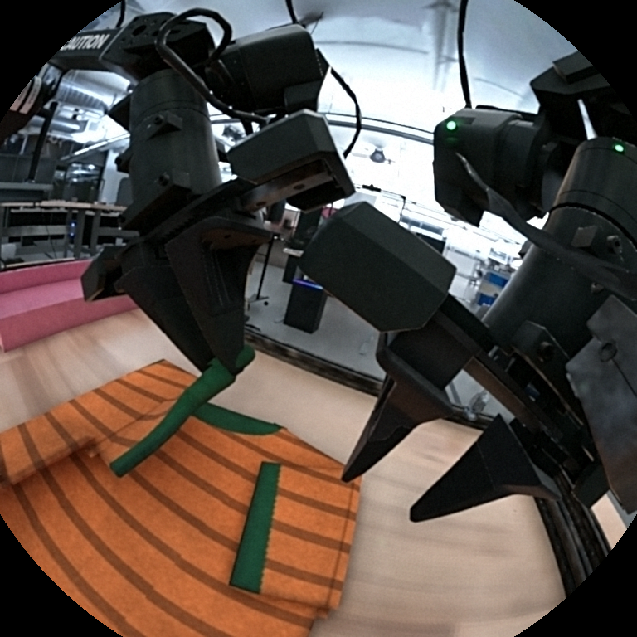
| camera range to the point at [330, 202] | 13.0 centimeters. |
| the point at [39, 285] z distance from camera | 26.6 centimeters. |
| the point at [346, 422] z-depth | 24.5 centimeters. |
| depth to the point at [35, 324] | 16.3 centimeters. |
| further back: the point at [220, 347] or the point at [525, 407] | The point at [220, 347]. |
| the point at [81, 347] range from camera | 20.3 centimeters. |
